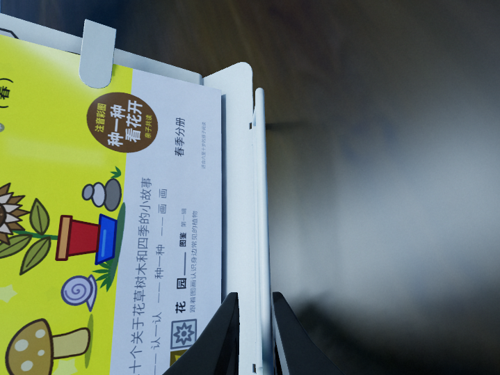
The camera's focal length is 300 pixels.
### Going 0.04 meters along the direction the fingers point: short of point [297, 148] still?
yes

### In the picture from the camera on the wrist, what's the up/down difference between point [90, 315] and the gripper's direction line (meters)? Reply in plain English.
0.014 meters down relative to the gripper axis.

### Along the gripper's forward direction, how far do the fingertips have left to point [462, 221] (meters)? Reply in plain English.
0.012 meters more.

### In the wrist view, how should the gripper be shifted to sit in line with point [297, 148] (meters)? Reply in plain English.
0.021 meters right and 0.042 meters up, roughly.

### Estimate the left/right move needed to align the gripper with point [462, 221]. [meters] Reply in plain English.
0.075 meters right, approximately.

### Forward gap along the approach axis between gripper tips and point [90, 315] (meters)? Reply in plain English.
Estimated 0.007 meters.

### Align with point [90, 315]: left or right? Reply in plain English.
left

